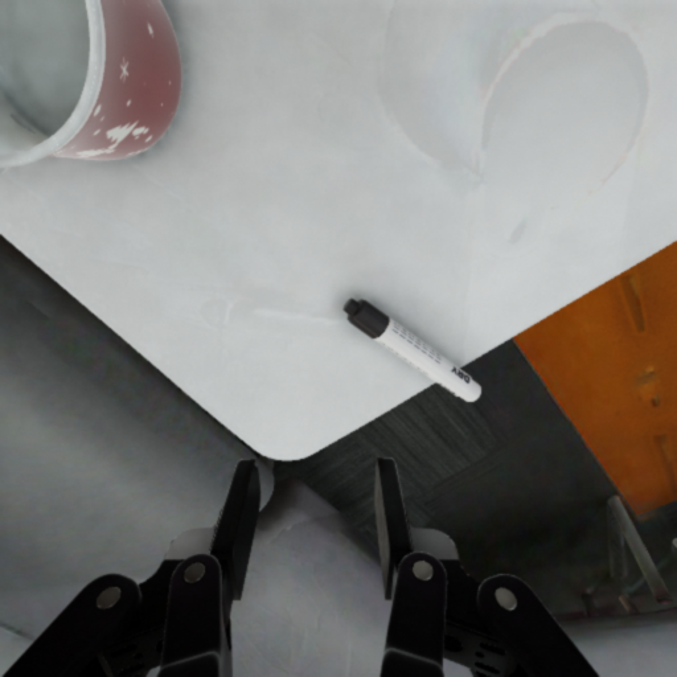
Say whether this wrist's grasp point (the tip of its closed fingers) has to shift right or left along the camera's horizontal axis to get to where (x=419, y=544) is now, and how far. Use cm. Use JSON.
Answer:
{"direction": "right", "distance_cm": 3.0}

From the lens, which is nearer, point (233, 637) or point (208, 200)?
point (208, 200)

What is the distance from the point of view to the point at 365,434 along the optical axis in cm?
112.0

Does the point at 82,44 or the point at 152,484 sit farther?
the point at 152,484

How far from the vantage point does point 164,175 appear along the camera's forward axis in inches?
8.45

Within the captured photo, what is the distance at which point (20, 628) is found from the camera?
0.72m

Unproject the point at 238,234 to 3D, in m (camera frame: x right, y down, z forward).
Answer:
(-0.060, -0.062, 0.231)

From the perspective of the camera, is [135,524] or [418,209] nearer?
[418,209]

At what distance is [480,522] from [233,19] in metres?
1.48

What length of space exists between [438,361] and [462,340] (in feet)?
0.09

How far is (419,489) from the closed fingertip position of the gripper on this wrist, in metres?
1.21

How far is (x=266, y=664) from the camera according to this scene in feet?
2.63

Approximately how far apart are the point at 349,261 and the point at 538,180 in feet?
0.40

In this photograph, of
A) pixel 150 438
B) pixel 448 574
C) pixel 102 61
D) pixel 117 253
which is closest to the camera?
pixel 448 574

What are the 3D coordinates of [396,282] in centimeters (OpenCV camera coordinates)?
(3.7, -3.7, 25.0)

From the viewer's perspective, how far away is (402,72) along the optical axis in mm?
200

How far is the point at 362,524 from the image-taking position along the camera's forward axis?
50.77 inches

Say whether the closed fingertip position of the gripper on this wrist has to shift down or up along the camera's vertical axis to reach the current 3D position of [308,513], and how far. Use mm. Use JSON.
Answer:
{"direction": "down", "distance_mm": 274}

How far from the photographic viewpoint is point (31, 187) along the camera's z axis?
0.21 metres

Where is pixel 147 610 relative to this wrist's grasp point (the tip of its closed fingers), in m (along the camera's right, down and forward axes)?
(-0.038, 0.015, -0.050)

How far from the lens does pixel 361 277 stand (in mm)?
247

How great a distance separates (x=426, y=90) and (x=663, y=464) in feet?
5.07

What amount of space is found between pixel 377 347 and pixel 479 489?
1.17 m

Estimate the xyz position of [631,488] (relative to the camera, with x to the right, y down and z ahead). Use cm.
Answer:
(98.1, 50.3, 128.6)

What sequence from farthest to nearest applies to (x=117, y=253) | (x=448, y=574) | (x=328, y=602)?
(x=328, y=602), (x=117, y=253), (x=448, y=574)

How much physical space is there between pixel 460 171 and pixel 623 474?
1.45 m

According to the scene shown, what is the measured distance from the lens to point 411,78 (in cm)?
20.1
